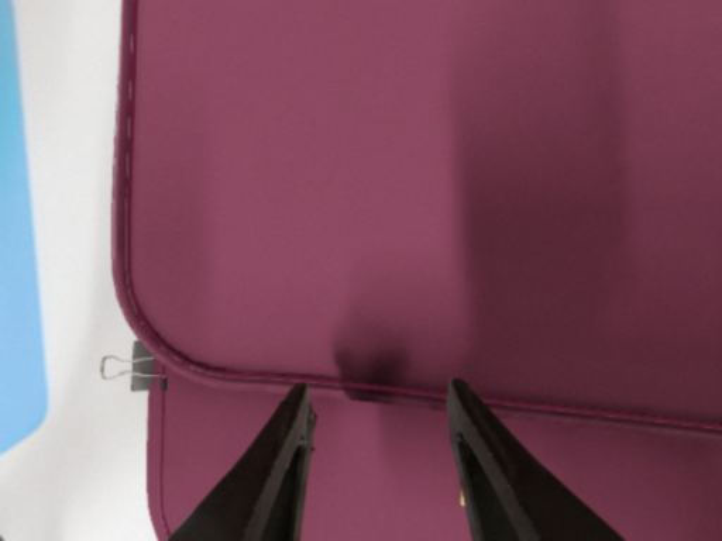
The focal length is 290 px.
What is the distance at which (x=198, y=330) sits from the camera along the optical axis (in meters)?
0.118

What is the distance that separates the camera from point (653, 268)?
10.2 centimetres

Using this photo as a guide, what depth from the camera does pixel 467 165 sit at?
10.0 centimetres

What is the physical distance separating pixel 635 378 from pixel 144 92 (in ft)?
0.690

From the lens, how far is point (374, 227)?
0.105 m

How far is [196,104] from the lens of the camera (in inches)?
4.10

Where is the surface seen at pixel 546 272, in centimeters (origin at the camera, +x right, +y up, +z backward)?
(6.6, -0.1, -10.4)

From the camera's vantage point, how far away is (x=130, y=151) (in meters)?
0.106

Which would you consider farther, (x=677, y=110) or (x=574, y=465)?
(x=574, y=465)

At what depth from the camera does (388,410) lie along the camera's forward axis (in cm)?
15.1

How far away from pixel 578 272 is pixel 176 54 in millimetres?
160

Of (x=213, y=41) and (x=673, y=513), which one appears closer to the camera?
(x=213, y=41)

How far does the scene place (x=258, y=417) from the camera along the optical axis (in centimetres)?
15.3

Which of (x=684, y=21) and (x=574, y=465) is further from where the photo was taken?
(x=574, y=465)

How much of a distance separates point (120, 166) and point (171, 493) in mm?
159

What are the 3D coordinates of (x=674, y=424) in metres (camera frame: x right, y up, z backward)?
(0.126, -0.062, -0.118)

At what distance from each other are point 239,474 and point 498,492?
5.4cm
